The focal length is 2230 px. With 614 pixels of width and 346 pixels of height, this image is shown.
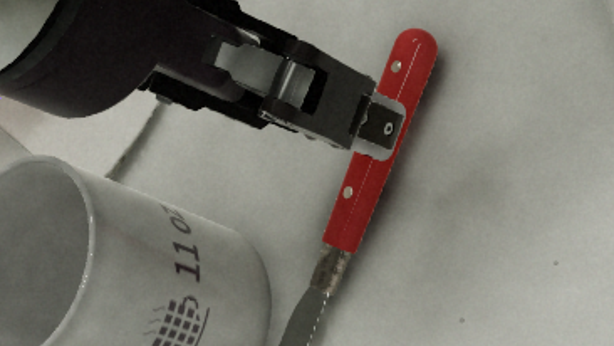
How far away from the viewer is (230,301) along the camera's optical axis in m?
0.826

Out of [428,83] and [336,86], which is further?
[428,83]

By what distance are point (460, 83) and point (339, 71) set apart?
117mm

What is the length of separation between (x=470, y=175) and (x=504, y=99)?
0.097ft

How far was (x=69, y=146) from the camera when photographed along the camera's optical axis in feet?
3.073

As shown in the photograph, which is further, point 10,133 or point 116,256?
point 10,133

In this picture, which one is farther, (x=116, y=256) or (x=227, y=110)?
(x=116, y=256)

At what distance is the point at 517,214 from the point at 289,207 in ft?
0.355

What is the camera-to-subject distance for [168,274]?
80.2 cm

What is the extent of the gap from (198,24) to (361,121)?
73 millimetres

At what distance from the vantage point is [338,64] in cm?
70.5

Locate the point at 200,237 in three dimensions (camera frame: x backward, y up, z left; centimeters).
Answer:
(-82.7, -2.4, 4.0)

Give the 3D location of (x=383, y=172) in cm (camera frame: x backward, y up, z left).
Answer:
(-81.8, 0.0, -2.8)

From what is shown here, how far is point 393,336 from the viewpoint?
2.631 feet

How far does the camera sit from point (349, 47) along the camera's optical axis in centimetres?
85.6

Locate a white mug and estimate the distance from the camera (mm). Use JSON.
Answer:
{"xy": [39, 262], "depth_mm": 857}

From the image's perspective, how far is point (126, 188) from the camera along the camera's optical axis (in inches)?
32.14

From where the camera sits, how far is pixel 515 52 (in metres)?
0.802
